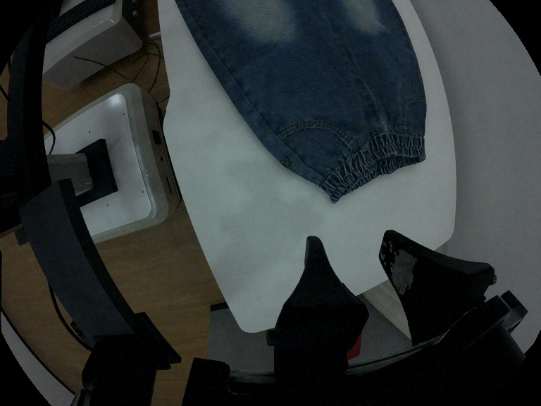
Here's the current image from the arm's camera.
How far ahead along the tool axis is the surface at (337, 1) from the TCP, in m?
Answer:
About 0.252 meters.
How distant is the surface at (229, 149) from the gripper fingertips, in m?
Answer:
About 0.212 meters.
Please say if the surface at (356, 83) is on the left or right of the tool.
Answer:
Right.
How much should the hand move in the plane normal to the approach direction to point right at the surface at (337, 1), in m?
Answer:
0.071 meters right, 0.328 meters up.
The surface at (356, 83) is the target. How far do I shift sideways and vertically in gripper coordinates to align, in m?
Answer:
0.078 meters right, 0.142 meters up.
